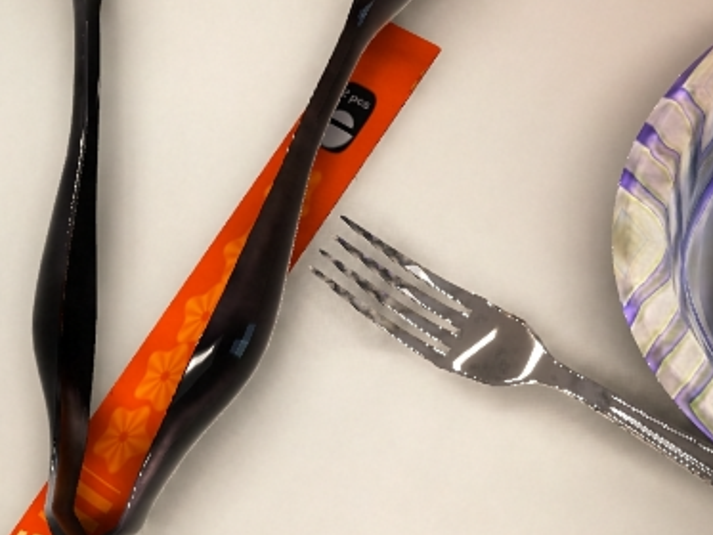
What is the distance between the camera and point (197, 264)? [millimeters] Leave out the unit.

281

Point (666, 522) — depth? [millimeters] Leave out the unit.

256

Please report the distance between the lens and point (551, 258). [millimeters] Leave out the unit.

279

What's the distance to point (691, 211) from the camera position? [millimeters] Leave out the unit.

262

